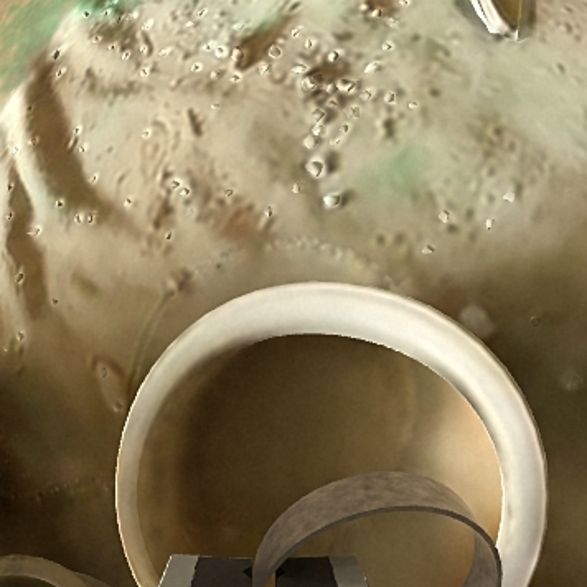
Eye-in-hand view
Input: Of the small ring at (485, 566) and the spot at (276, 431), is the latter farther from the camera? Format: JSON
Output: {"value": true}
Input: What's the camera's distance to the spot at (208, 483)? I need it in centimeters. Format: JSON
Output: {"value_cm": 18.1}
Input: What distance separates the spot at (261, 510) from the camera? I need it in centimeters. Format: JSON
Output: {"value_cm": 18.1}
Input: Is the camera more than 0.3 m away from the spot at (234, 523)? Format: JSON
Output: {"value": false}
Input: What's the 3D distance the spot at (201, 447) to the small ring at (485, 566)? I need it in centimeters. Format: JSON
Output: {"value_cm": 12.7}
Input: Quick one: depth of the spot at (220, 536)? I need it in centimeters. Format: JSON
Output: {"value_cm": 17.5}
